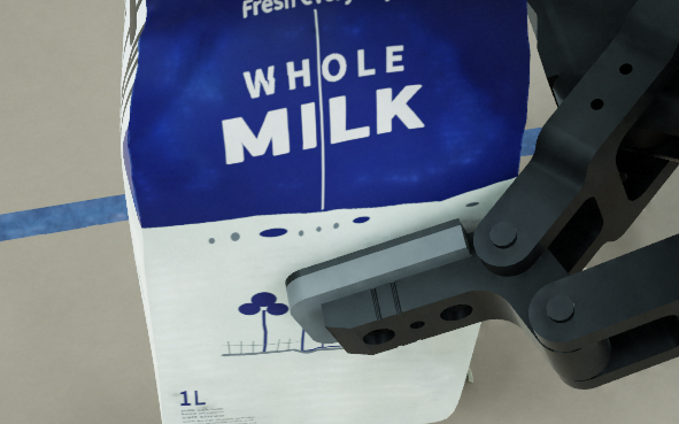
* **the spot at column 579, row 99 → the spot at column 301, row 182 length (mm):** 55
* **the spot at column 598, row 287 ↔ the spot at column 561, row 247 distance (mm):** 29
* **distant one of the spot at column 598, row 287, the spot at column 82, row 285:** spot at column 82, row 285
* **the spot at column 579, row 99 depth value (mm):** 267
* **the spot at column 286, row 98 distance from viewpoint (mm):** 248
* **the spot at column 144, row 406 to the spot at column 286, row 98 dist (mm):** 172
